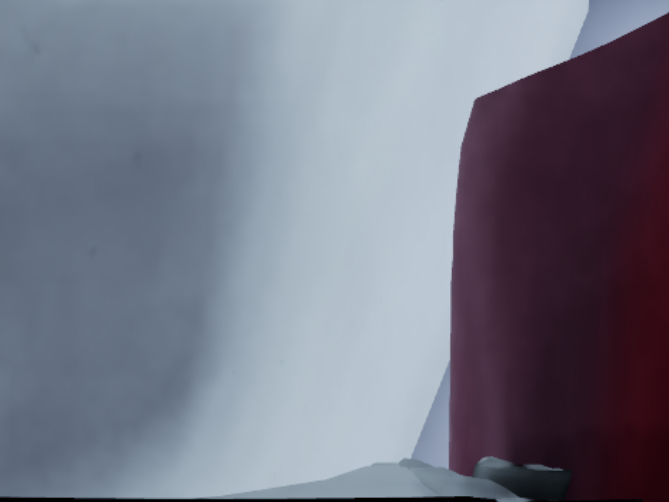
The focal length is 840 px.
the depth at the spot at pixel (488, 193) (m)? Format: JSON Answer: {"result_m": 0.104}
the depth at the spot at pixel (42, 455) (m)? Format: JSON Answer: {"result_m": 0.243}
the depth at the spot at pixel (571, 249) (m)? Format: JSON Answer: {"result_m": 0.057}
the depth at the spot at pixel (105, 235) (m)? Format: JSON Answer: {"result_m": 0.236}
the depth at the spot at pixel (418, 339) (m)? Format: JSON Answer: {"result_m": 0.647}
